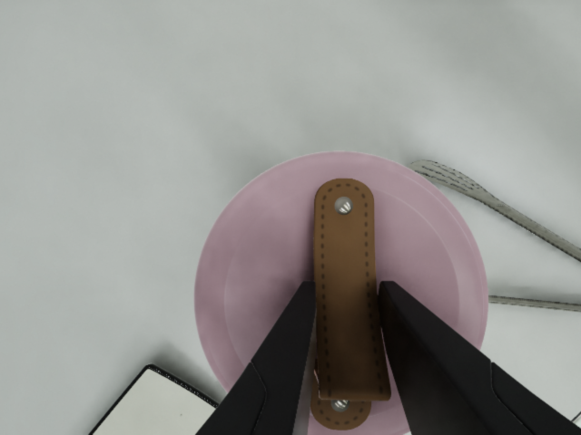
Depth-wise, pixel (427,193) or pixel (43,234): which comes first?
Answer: Pixel (427,193) is nearer the lens.
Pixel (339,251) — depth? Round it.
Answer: Depth: 9 cm.
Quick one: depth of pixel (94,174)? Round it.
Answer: It's roughly 27 cm from the lens.
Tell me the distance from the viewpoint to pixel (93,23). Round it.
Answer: Estimated at 27 cm.
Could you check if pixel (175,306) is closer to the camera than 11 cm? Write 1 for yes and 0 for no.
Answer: 0
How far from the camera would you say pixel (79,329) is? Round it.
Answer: That's 27 cm.
